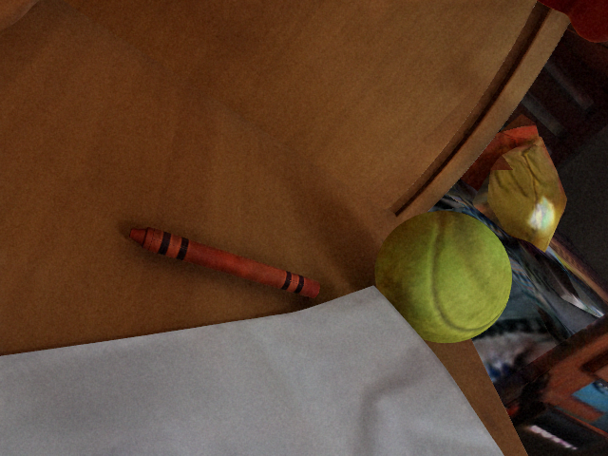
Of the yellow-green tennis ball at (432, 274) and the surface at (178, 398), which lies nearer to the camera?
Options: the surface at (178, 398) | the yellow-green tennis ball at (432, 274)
the surface at (178, 398)
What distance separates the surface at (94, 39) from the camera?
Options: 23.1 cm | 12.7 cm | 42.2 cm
23.1 cm
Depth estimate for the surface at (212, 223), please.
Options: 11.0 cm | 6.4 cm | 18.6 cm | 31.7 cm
18.6 cm
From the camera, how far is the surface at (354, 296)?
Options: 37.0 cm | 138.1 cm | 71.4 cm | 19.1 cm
19.1 cm
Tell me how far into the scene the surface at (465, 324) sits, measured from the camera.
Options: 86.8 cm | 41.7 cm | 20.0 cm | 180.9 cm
20.0 cm
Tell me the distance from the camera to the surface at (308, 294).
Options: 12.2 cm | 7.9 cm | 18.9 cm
18.9 cm
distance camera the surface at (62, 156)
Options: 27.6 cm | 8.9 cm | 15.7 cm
15.7 cm
